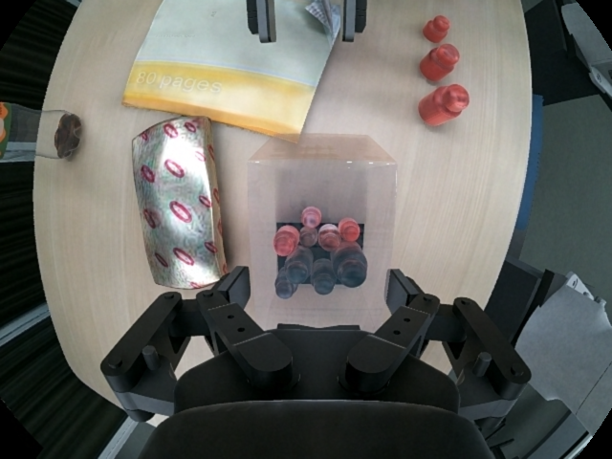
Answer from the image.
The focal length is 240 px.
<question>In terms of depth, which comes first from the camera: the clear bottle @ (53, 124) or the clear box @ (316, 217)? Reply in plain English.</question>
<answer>Between the clear box @ (316, 217) and the clear bottle @ (53, 124), the nearer to the camera turns out to be the clear box.</answer>
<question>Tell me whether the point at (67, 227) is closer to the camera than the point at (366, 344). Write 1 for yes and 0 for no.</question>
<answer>0</answer>
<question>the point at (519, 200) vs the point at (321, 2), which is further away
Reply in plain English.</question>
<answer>Between the point at (519, 200) and the point at (321, 2), the more distant from the lens is the point at (519, 200).</answer>
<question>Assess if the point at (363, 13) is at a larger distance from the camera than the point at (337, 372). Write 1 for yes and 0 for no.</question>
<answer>1</answer>
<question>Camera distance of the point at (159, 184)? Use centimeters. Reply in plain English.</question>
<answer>By my estimate, the point at (159, 184) is 17.7 centimeters from the camera.</answer>
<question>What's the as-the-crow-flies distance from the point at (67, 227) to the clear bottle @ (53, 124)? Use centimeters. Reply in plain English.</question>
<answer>The distance separating the point at (67, 227) and the clear bottle @ (53, 124) is roughly 15.2 centimeters.</answer>
